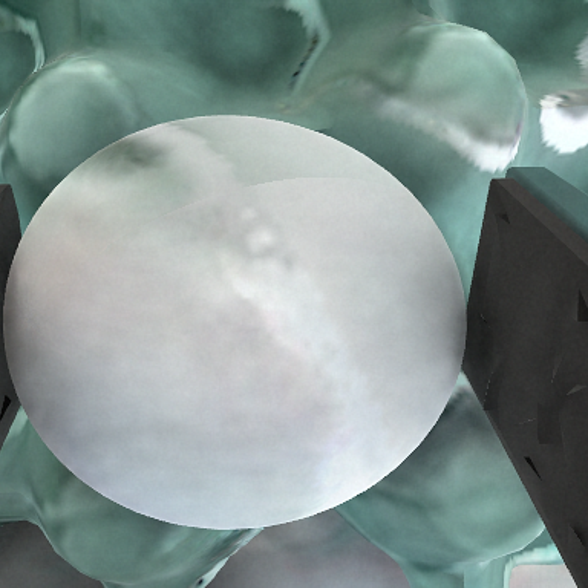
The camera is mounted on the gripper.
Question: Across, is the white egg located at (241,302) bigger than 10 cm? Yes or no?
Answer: no

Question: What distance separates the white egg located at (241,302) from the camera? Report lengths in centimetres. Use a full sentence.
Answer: Looking through the camera, the white egg located at (241,302) is about 5.5 cm away.

